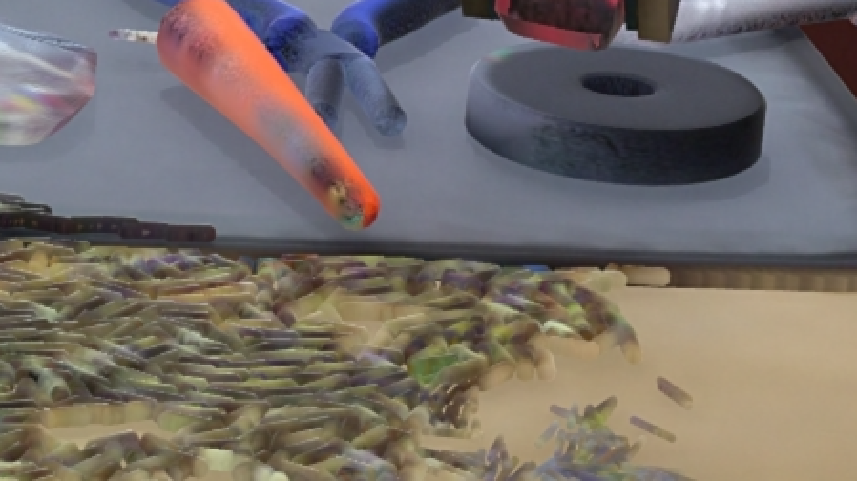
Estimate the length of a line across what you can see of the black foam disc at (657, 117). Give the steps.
Physical size ≈ 6.2 cm
Opposite edges: (468, 95), (763, 130)
Size in the image = √((763 - 468)² + (130 - 95)²) = 297 px
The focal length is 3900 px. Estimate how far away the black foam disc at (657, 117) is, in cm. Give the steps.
Distance = focal length × physical size / size in the image = 3900 × 6.2 / 297 = 81.4 cm
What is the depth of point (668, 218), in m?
0.785
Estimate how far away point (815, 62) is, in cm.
89.9
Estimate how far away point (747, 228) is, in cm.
78.4
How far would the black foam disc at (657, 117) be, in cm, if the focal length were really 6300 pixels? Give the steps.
Distance = focal length × physical size / size in the image = 6300 × 6.2 / 297 = 131.5 cm
